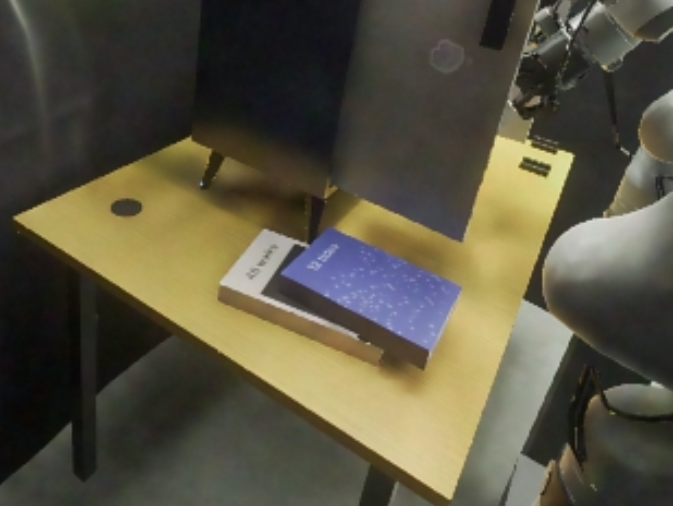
From the camera's point of view, which is nearer: the point at column 404, row 422 or the point at column 258, row 463? the point at column 404, row 422
Give me the range from the camera to the blue book at column 382, row 288. ~90.9 cm
How far is the point at column 188, row 472 from me, looking through this camera? ~152.7 cm
which one is more distant the point at column 525, row 243 or the white book at column 264, row 267 the point at column 525, row 243
What's the depth to the point at column 120, row 284? ~90.8 cm
